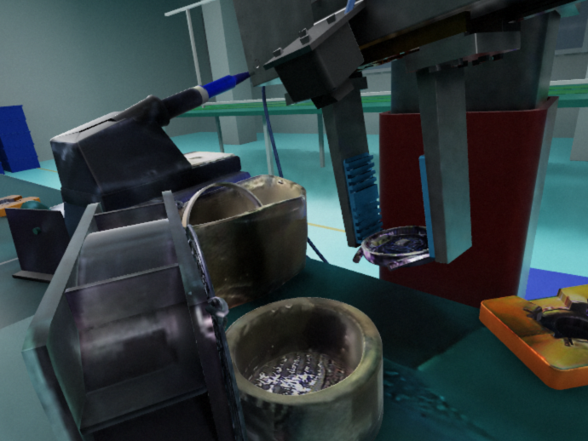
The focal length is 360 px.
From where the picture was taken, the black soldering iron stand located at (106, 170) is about 278 millimetres away.
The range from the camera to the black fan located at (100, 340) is 104 millimetres.
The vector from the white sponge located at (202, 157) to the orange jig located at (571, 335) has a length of 340 millimetres.
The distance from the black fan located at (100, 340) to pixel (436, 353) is 210 millimetres.
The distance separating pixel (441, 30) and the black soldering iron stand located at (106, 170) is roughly 248 millimetres.
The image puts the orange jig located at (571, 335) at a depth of 246 millimetres.
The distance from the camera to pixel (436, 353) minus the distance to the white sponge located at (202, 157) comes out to -133 millimetres.
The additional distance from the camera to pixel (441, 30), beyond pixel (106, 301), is 20 millimetres.
